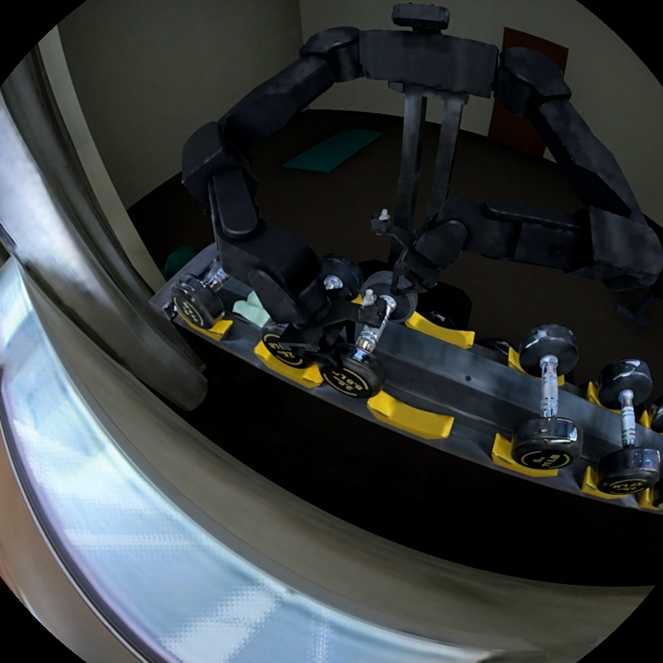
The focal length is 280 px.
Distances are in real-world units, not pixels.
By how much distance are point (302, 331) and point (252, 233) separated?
0.13 metres

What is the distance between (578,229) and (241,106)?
0.59 metres

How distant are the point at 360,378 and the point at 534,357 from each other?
0.35 meters

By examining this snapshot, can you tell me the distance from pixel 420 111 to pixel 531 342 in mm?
572

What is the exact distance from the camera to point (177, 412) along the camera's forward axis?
3.941 ft

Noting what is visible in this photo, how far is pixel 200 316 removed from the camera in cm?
50.7

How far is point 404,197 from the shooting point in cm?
72.9

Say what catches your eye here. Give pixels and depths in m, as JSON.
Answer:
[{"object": "larger black dumbbell", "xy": [188, 293], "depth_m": 0.476}]

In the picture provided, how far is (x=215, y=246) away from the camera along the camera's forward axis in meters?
0.73

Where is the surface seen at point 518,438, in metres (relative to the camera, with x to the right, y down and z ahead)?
(0.283, 0.162, 0.343)

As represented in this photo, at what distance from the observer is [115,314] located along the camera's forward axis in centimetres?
66.4

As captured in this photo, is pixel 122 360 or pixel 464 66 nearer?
pixel 464 66

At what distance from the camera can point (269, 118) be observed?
16.75 inches

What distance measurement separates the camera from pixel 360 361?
39.1 centimetres

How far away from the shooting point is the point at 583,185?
29.3 centimetres

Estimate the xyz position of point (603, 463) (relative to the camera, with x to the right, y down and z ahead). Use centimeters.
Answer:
(48.4, 23.5, 29.7)

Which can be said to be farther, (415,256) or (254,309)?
(254,309)

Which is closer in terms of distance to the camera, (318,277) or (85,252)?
(318,277)
